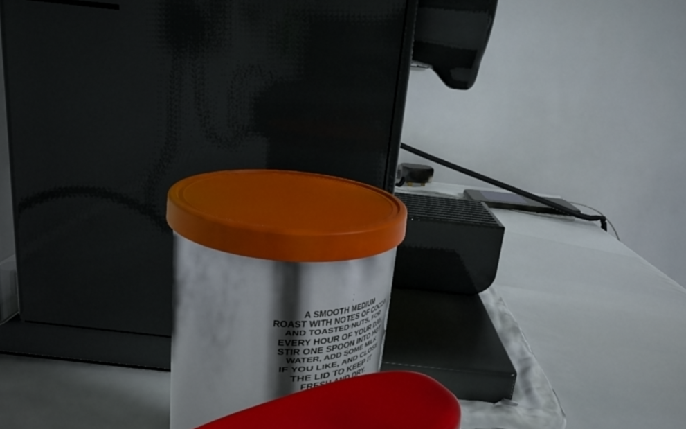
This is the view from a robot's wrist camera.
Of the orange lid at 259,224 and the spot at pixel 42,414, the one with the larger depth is the spot at pixel 42,414.
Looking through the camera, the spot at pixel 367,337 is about 17 centimeters away.
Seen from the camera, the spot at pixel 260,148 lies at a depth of 27 centimeters.
